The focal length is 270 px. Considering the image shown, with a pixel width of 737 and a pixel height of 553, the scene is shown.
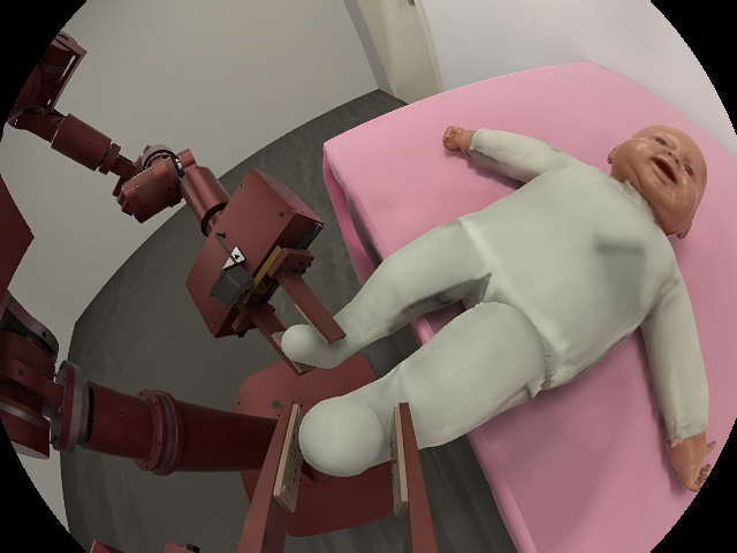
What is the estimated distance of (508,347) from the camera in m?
0.130

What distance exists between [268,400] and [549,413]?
0.812 m

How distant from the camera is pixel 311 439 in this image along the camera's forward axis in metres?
0.069

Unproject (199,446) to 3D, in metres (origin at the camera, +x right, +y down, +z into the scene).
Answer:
(-0.262, 0.264, 0.307)

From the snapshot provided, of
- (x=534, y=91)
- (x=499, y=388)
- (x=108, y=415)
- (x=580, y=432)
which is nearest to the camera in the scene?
(x=499, y=388)

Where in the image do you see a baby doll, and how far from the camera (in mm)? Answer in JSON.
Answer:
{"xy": [555, 262], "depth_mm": 155}

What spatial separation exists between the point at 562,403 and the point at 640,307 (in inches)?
3.81

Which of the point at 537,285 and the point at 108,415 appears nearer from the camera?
the point at 537,285

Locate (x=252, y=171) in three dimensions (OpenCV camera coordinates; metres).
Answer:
(-0.100, -0.091, 0.208)

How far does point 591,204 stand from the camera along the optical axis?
15.9cm

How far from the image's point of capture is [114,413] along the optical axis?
0.679ft

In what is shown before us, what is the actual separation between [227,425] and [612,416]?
21.11 inches

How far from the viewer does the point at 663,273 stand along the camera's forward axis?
0.120 m

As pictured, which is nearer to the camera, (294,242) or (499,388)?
(499,388)

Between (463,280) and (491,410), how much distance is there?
0.095 m

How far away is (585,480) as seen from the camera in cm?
12.0

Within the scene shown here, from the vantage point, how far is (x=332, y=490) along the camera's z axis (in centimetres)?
56.9

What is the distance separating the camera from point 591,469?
0.123 m
